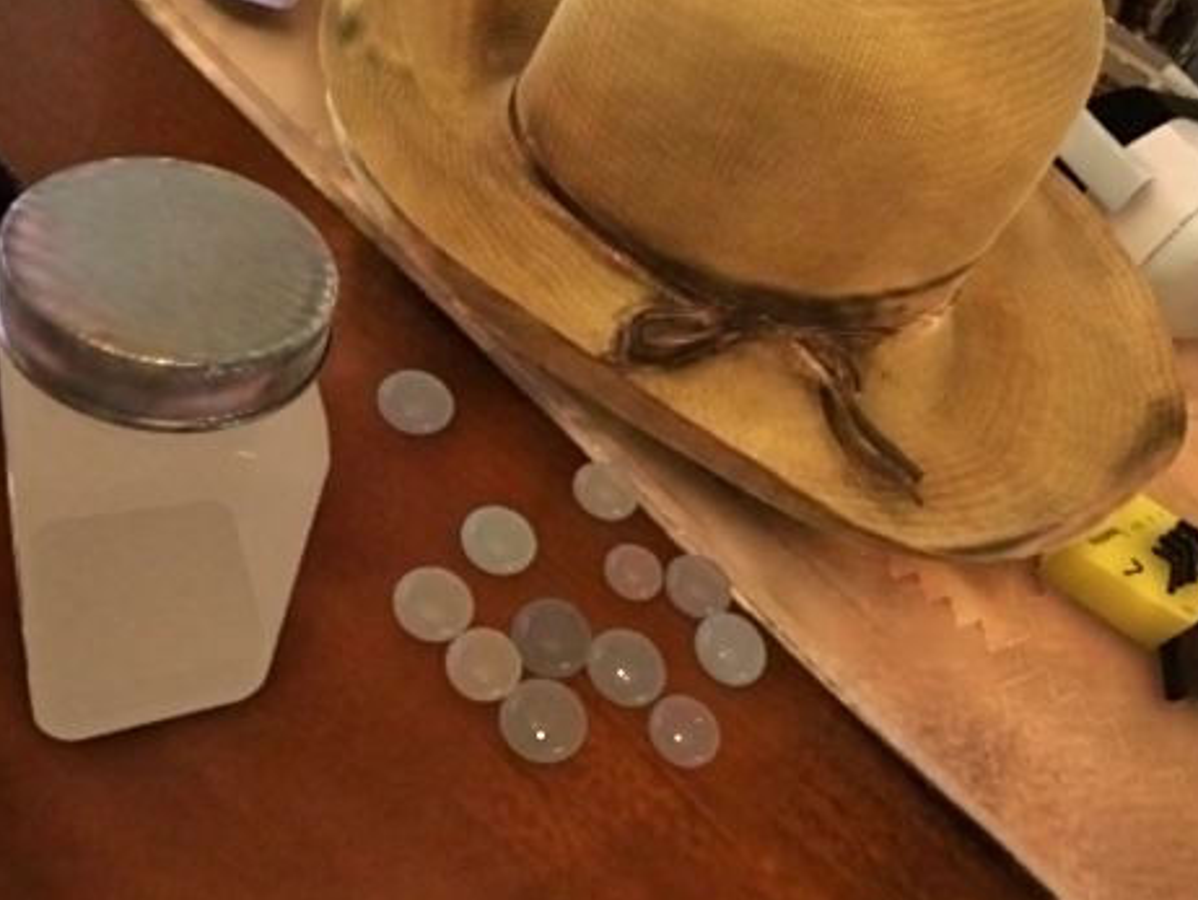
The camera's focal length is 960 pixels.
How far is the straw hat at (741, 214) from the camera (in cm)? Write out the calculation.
Actual size: about 19.5 cm
Endpoints: (433, 280), (1063, 146)
Size in pixels = sqrt((1063 - 433)^2 + (280 - 146)^2) = 644 px
Depth = focal length * actual size / size in pixels = 960 * 19.5 / 644 = 29.1 cm
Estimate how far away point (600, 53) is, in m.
0.297
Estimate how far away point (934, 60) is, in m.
0.259
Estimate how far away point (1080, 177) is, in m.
0.460
